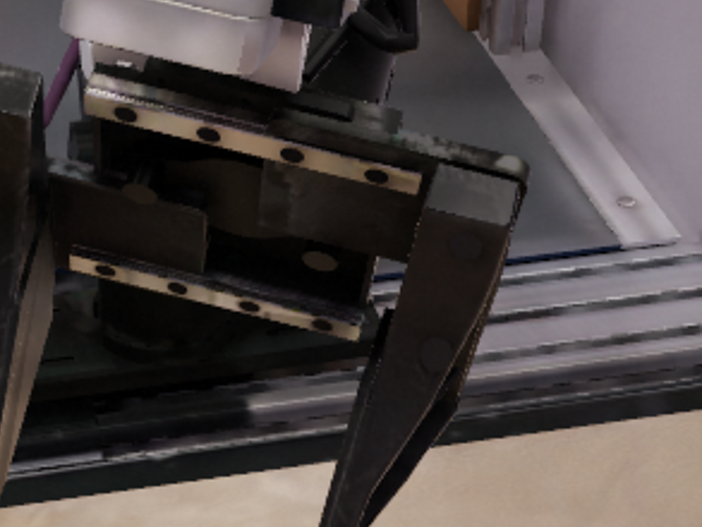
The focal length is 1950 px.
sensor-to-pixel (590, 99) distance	116.9 centimeters.
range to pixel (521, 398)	95.7 centimeters.
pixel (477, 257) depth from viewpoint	44.6 centimeters.
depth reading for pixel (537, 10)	119.6 centimeters.
